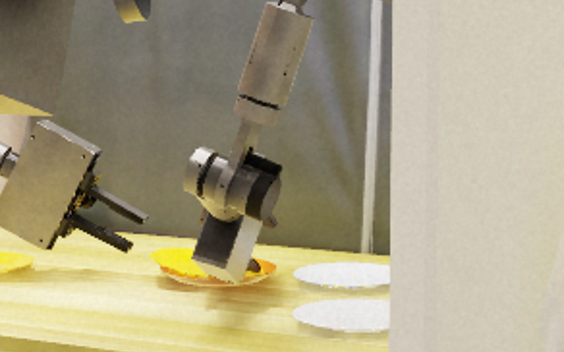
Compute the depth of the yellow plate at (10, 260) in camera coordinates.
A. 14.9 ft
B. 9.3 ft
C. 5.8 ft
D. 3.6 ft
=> C.
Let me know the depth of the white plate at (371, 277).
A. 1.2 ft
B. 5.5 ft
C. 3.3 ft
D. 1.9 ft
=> B.
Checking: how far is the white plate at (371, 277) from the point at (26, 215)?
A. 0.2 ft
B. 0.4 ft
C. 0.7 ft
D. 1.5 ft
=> D.
